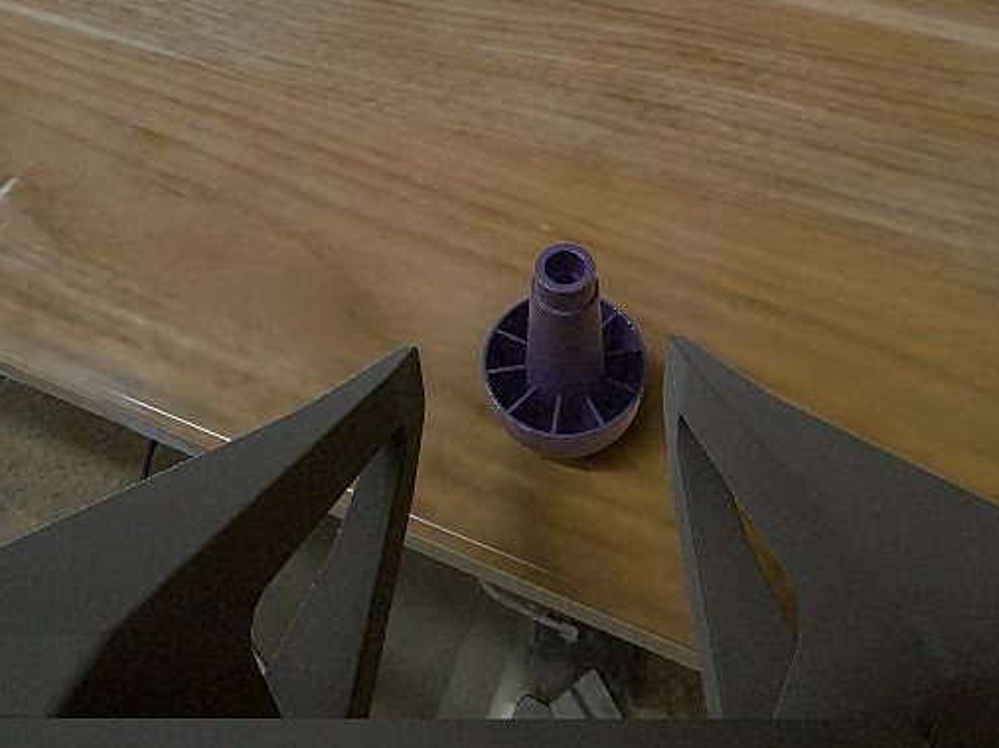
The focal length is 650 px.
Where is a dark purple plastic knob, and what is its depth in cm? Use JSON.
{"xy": [563, 332], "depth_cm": 11.8}
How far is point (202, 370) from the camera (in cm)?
15.7
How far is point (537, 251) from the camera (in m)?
0.18
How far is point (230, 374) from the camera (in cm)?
15.7
